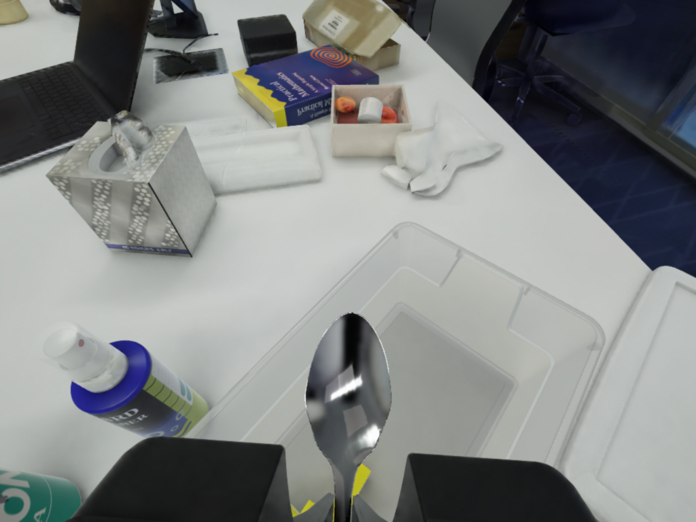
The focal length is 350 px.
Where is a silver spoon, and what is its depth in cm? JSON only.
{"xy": [363, 406], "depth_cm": 15.9}
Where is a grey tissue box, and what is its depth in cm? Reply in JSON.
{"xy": [126, 193], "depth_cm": 38.1}
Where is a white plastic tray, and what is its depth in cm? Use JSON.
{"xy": [229, 159], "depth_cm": 57.2}
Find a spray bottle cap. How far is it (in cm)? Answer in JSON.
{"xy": [68, 352], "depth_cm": 18.8}
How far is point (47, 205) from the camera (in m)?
0.53
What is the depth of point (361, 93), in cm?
64.2
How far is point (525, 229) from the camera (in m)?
0.50
